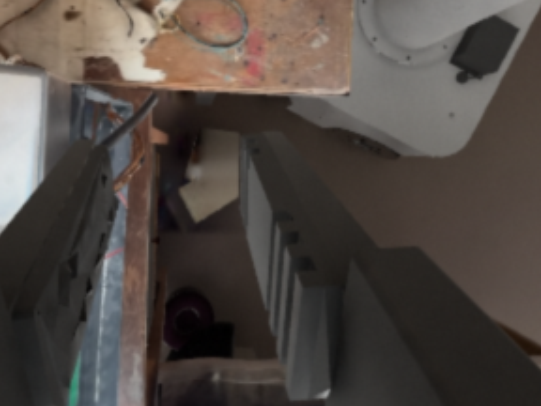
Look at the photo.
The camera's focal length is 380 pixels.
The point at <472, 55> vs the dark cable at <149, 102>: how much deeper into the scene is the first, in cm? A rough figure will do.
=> About 61 centimetres
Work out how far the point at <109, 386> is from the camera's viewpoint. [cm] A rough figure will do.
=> About 32 centimetres
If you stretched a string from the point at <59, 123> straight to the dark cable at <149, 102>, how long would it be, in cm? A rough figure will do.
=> About 9 centimetres
